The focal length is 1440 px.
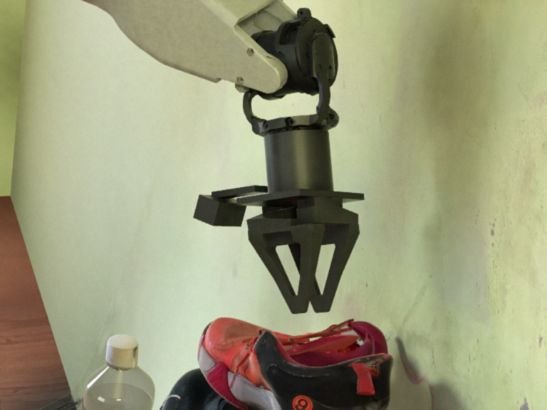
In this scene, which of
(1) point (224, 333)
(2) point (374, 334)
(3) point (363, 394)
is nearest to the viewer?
(3) point (363, 394)

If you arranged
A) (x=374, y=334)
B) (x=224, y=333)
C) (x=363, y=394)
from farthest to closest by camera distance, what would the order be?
(x=224, y=333)
(x=374, y=334)
(x=363, y=394)

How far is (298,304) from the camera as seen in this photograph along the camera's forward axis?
121.5cm

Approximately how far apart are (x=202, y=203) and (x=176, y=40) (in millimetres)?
147

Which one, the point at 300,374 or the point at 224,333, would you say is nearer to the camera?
the point at 300,374

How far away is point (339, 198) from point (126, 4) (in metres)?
0.26

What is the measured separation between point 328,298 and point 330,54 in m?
0.21

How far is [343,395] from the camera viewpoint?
120.6 centimetres

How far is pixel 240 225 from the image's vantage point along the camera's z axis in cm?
130.7

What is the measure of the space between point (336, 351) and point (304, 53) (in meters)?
0.29

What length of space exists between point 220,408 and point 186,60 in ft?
1.20

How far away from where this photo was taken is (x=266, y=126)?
1239 millimetres

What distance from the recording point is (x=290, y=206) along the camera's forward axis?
4.185ft

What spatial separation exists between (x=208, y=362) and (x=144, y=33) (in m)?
0.32

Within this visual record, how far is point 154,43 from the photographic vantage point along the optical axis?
4.145 ft

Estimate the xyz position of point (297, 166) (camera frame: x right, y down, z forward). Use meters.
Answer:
(0.020, -0.032, 1.220)

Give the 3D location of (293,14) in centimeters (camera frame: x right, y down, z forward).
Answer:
(1.7, -17.0, 128.0)

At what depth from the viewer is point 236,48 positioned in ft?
4.01

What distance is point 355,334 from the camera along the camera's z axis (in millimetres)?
1316

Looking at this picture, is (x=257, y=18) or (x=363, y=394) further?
(x=257, y=18)

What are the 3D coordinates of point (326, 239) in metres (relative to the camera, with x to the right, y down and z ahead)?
(0.046, 0.030, 1.255)

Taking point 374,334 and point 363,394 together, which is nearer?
point 363,394

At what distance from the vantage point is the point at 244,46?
1218 mm
